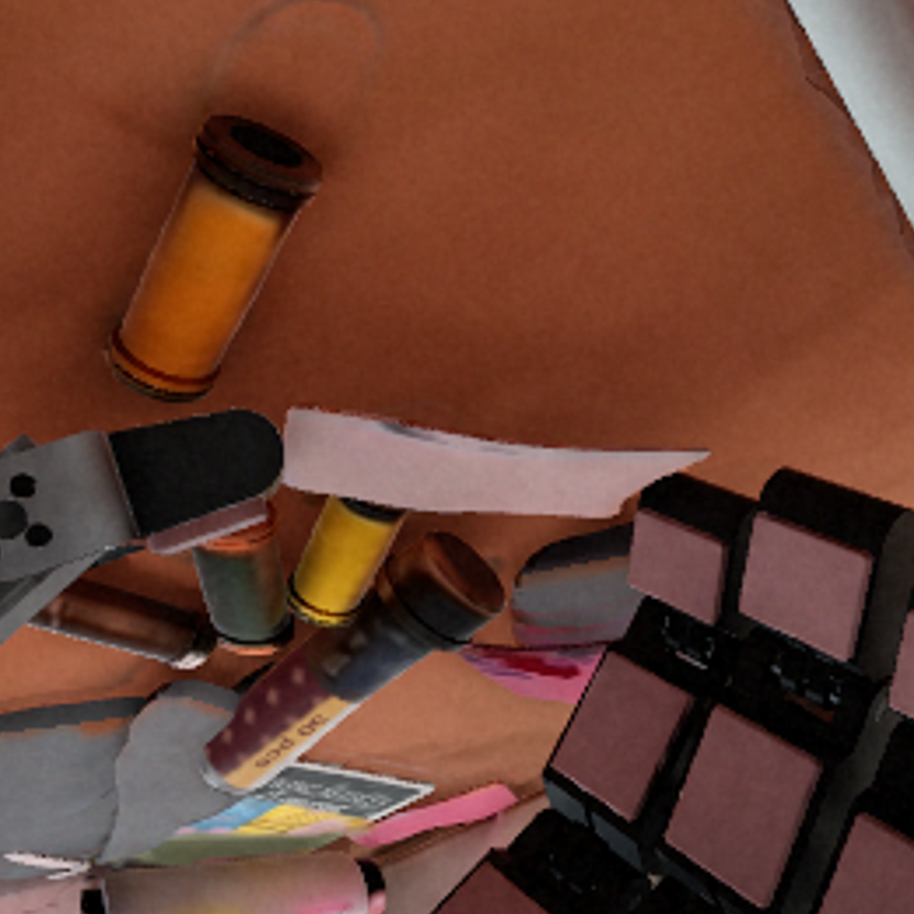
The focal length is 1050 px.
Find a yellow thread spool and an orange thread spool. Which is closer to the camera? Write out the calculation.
Yellow thread spool: at (337, 551), depth ≈ 25.5 cm
Orange thread spool: at (190, 260), depth ≈ 17.7 cm
Comparison: 17.7 < 25.5
Answer: orange thread spool
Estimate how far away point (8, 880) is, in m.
0.395
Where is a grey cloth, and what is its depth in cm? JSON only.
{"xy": [82, 793], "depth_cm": 33.9}
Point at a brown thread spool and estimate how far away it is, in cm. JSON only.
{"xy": [106, 621], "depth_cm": 26.0}
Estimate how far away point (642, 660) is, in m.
0.238
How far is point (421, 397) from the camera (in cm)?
24.2
